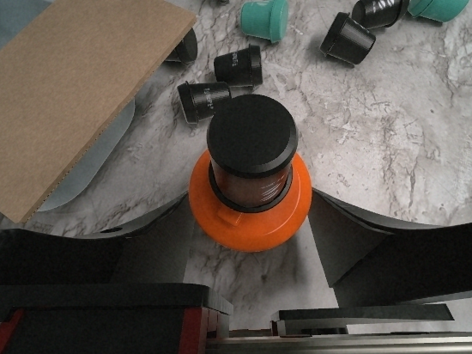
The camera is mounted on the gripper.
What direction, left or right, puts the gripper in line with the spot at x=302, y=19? Going by the photo, right.
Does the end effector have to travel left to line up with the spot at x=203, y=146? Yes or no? Yes
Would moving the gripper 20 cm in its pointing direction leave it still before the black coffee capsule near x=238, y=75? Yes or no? No
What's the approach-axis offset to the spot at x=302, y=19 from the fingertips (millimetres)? Still 195 mm.
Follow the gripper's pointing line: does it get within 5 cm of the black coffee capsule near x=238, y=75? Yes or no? Yes
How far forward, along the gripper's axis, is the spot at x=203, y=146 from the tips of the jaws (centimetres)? Something like 5 cm.
